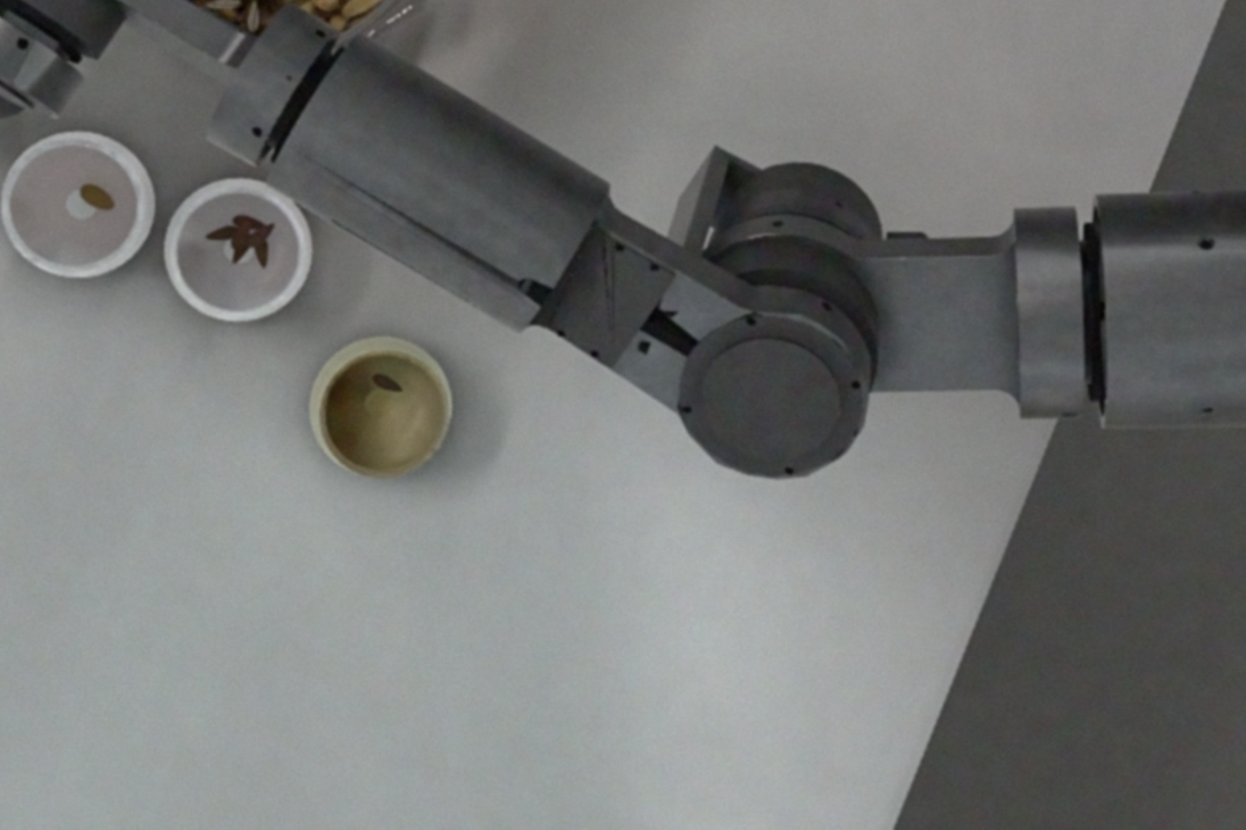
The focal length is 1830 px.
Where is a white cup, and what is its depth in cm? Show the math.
Location: (94, 236)
Edges: (2, 204), (154, 204)
Span in pixels = 154 − 2 = 152 px
Actual span ≈ 7.6 cm
Depth = focal length × actual span ÷ span in pixels = 1830 × 7.6 ÷ 152 = 91.5 cm
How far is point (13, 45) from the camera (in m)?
0.658
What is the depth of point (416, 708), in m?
1.047
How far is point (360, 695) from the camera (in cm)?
103.9
